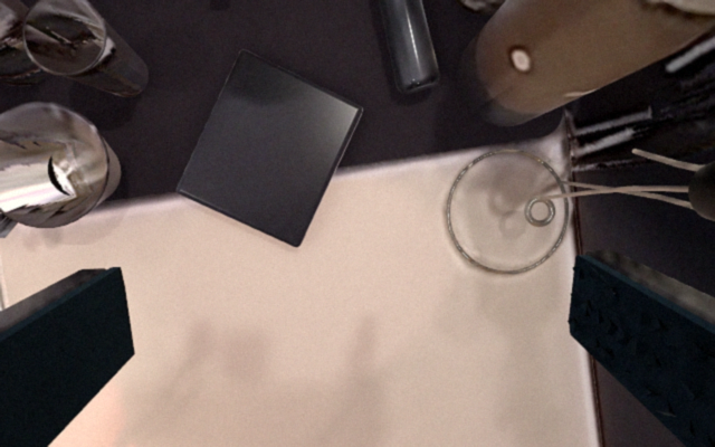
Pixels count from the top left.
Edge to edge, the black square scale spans 87 millimetres.
